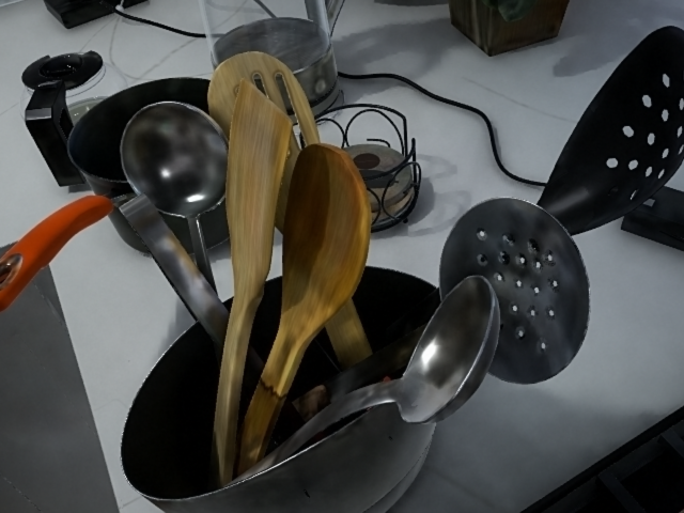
Input: is point <60, 128> closer than 38 cm to the camera
Options: No | Yes
Output: No
Input: how far the wooden spoon located at <311, 278> from the stove grate located at <671, 445>
Options: 18 cm | 83 cm | 50 cm | 29 cm
Output: 29 cm
Input: Along the viewing direction, how far away is the metal utensil located at <421, 399>?
Options: 11 cm | 18 cm | 7 cm | 29 cm
Output: 29 cm
Input: i need the depth for the metal skimmer located at <566, 338>
Options: 143 cm | 46 cm | 81 cm | 26 cm
Output: 26 cm
